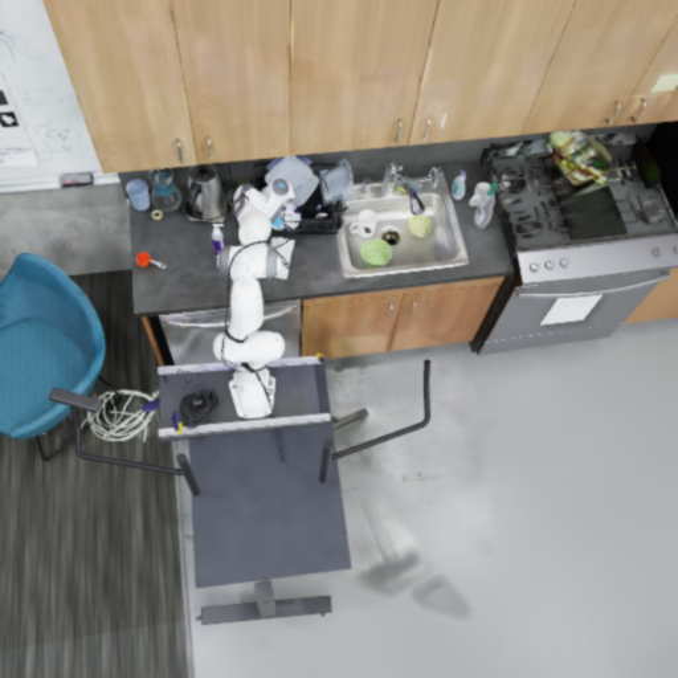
Depth of the cabinet door near (229, 66) from the viewer? Give it in cm. Answer: 234
Depth of the spot at pixel (368, 317) from the viewer? Give it in cm. Answer: 343
Depth of the spot at pixel (99, 521) from the viewer? Give it in cm. Answer: 347
Depth of the spot at pixel (281, 13) from the viewer? Give it in cm. Answer: 219
Depth of the spot at pixel (192, 307) from the viewer? Give it in cm. Answer: 303
